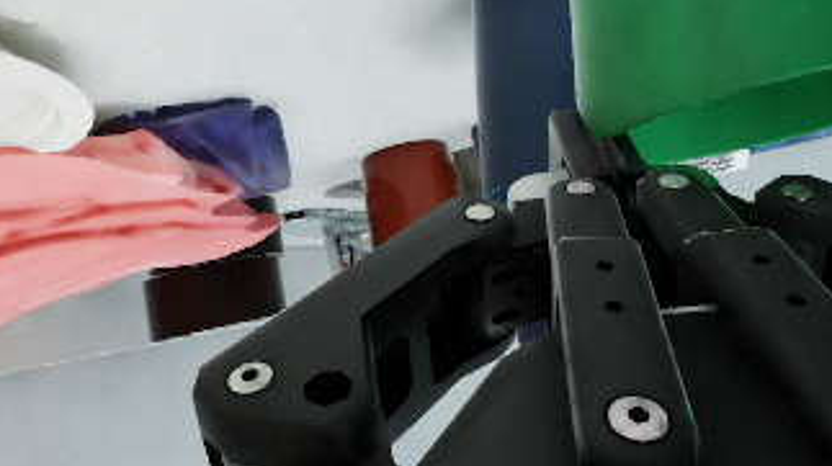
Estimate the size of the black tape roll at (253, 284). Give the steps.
Real size ≈ 10.9 cm
Edges: (144, 311), (283, 283)
Apparent size = sqrt((283 - 144)^2 + (311 - 283)^2) = 142 px
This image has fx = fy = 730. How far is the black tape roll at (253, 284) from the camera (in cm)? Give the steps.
Distance from the camera = focal length * real size / apparent size = 730 * 10.9 / 142 = 56.0 cm
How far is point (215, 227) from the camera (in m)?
0.444
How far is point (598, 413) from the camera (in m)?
0.075
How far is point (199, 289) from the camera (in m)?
0.561
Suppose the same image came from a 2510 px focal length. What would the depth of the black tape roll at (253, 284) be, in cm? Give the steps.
Distance from the camera = focal length * real size / apparent size = 2510 * 10.9 / 142 = 192.7 cm
